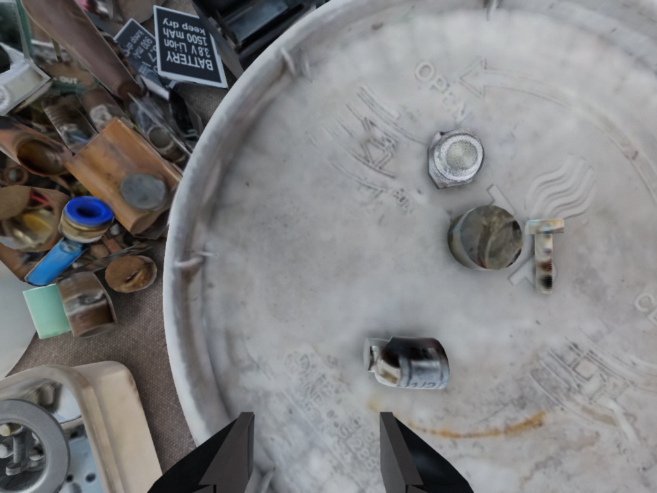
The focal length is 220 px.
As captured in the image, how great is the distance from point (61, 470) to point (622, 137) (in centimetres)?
43.1

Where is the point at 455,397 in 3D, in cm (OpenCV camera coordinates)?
(9.0, 10.7, 15.6)

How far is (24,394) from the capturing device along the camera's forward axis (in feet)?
0.482

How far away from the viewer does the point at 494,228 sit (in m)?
0.146

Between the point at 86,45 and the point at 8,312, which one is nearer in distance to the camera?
the point at 86,45

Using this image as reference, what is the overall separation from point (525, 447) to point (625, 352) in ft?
0.321

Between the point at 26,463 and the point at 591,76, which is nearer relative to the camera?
the point at 26,463

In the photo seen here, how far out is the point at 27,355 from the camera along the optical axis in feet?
0.580

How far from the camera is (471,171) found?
0.503 ft

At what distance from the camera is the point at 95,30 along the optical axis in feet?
0.466

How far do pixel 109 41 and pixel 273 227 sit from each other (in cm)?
20.3

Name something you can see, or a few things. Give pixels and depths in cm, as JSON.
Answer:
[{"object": "round cap", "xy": [480, 243], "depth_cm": 14.4}, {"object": "orange-brown block", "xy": [102, 170], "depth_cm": 14.3}, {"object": "brown pipe fitting", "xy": [91, 303], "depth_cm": 15.3}, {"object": "plastic box", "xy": [122, 432], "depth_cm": 14.3}, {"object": "silver metal cylinder", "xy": [392, 367], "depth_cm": 12.9}, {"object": "silver-grey metal hexagonal block", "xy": [443, 160], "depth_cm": 15.3}]

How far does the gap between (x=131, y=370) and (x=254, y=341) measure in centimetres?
10.5

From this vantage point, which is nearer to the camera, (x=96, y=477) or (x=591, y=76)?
(x=96, y=477)

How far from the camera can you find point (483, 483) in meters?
0.150

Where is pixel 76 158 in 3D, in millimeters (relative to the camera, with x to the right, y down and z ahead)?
(-163, -56, 143)

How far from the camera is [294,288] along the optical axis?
16.2 cm

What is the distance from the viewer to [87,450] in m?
0.139
